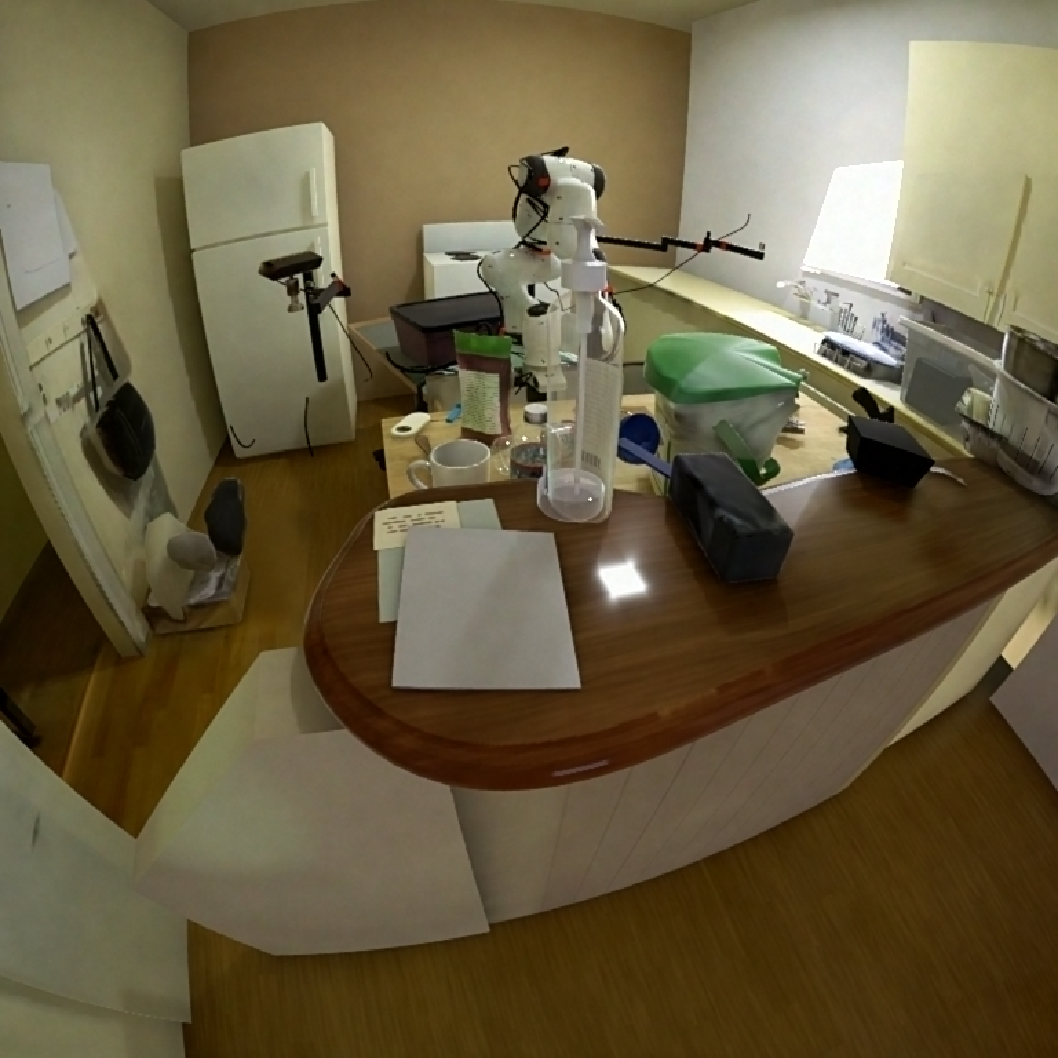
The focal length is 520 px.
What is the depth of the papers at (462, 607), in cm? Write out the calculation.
Physical size ~ 12.5 cm
Edge pixels: (399, 606), (567, 611)
Size in the image = sqrt((567 - 399)**2 + (611 - 606)**2) = 168 px
Depth = focal length * physical size / size in the image = 520 * 12.5 / 168 = 38.7 cm
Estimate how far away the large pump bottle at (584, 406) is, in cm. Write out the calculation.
Physical size ~ 6.3 cm
Edge pixels: (547, 404), (621, 408)
Size in the image = sqrt((621 - 547)**2 + (408 - 404)**2) = 74 px
Depth = focal length * physical size / size in the image = 520 * 6.3 / 74 = 44.3 cm
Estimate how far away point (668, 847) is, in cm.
89.6
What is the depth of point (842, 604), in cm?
39.3
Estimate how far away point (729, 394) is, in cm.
60.1
